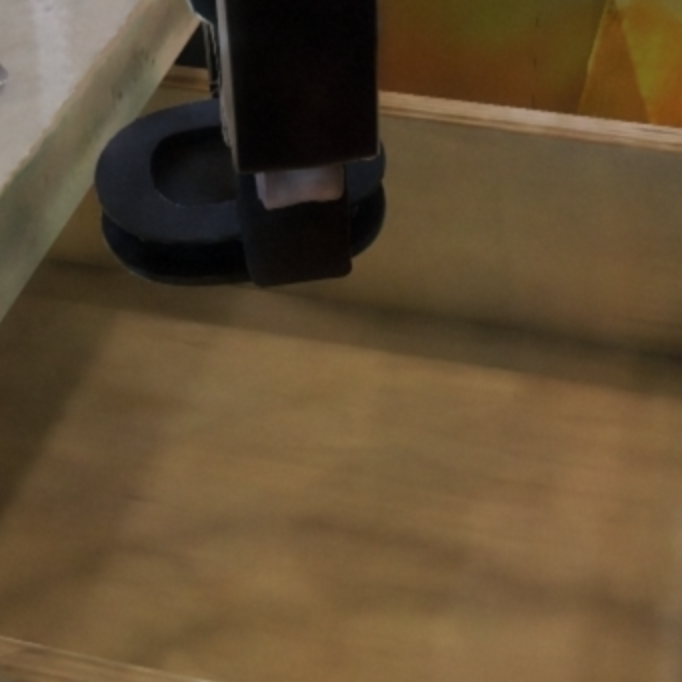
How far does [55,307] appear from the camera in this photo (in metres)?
0.661

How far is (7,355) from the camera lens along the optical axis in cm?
64.0

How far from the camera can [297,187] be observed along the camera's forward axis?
0.341 meters

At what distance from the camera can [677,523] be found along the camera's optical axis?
1.877 ft

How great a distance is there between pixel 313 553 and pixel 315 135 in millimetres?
268

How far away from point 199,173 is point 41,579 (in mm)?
208

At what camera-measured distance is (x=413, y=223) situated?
627 millimetres

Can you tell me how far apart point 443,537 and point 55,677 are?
0.594 feet

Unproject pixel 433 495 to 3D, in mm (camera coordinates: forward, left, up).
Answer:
(583, -30, -49)

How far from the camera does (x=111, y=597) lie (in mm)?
552

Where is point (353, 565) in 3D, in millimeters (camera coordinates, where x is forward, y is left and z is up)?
(560, -4, -69)

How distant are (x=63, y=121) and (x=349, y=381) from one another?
178 millimetres

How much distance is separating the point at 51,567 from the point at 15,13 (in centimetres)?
17.1

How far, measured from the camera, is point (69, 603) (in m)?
0.550

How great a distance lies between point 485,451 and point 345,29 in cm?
31.3

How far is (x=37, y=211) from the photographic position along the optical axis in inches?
18.81

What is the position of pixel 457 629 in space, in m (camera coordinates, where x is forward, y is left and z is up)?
(0.540, -0.034, -0.085)

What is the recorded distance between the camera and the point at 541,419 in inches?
24.01
